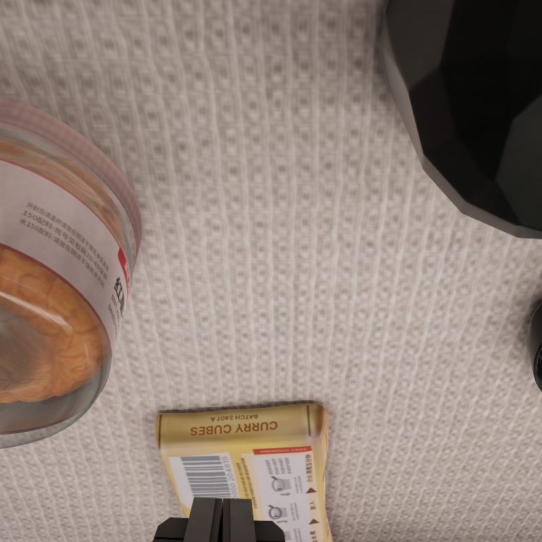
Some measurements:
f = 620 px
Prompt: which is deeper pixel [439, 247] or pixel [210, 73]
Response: Pixel [439, 247].

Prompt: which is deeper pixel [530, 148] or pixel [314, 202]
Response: Pixel [314, 202].

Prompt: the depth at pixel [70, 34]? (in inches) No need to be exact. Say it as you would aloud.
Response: Seven inches.

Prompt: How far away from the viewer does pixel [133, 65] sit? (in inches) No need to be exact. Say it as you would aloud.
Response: Seven inches.

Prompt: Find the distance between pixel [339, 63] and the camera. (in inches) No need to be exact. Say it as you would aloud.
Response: Seven inches.

